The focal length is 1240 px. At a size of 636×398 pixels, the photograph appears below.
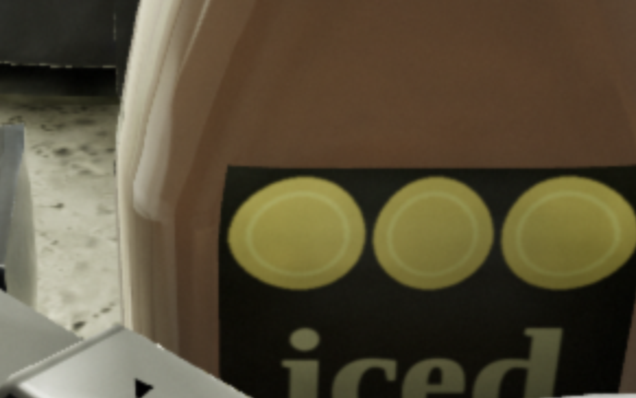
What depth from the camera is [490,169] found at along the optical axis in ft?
0.394

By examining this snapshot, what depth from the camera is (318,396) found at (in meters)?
0.132

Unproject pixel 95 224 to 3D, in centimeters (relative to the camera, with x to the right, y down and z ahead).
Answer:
(-6.1, 0.7, 33.5)

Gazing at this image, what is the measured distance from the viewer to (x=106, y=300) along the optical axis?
30.4 centimetres

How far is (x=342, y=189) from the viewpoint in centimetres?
12.0

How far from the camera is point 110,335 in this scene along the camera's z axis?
0.318ft

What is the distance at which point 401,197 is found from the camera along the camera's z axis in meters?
0.121

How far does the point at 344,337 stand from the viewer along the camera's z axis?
0.420ft

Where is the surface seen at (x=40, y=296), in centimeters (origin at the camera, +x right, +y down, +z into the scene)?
(-6.9, 2.4, 30.5)

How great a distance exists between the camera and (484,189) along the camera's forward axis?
12.1cm

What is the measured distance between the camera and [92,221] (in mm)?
336

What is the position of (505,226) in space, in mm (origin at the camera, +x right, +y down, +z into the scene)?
(18, 3, 122)

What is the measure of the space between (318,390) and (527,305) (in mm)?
23
